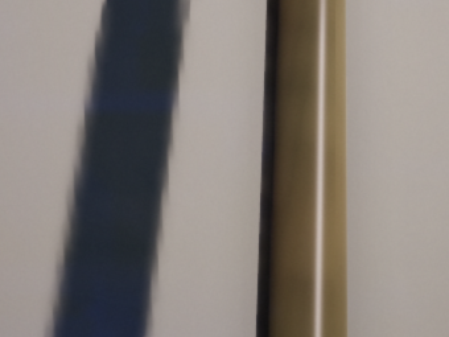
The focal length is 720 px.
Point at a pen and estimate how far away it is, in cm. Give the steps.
Location: (296, 58)
Endpoints: (264, 83), (347, 83)
Apparent size = 347 - 264 = 83 px
Physical size ≈ 1.0 cm
Depth = focal length · physical size / apparent size = 720 · 1.0 / 83 = 8.7 cm
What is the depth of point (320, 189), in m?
0.083
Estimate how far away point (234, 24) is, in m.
0.128
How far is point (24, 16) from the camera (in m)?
0.128
